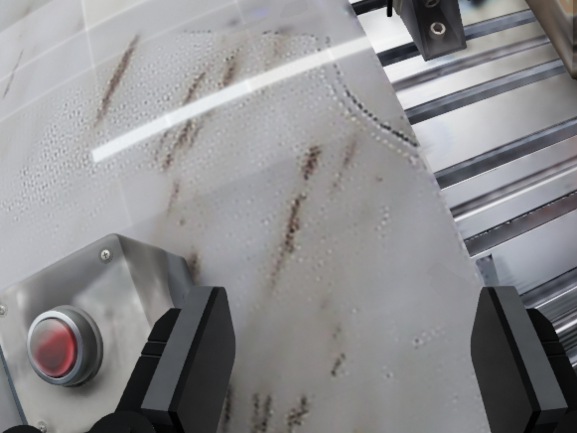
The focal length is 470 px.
Who's farther from the camera here, pixel (438, 366) or pixel (95, 82)?
(1) pixel (438, 366)
(2) pixel (95, 82)
(2)

Identify the one closer to the camera: pixel (370, 178) or pixel (207, 370).
(1) pixel (207, 370)
(2) pixel (370, 178)
(1)

Tell me the distance between the camera and pixel (189, 97).
(1) 423 mm
(2) 275 mm
(3) 650 mm
(2)

Tell me the distance from the viewpoint to pixel (269, 295).
(1) 534 mm
(2) 247 mm
(2)

What is the Euclidean distance between pixel (95, 82) and pixel (269, 295)?
(1) 179 mm
(2) 121 mm
(1)

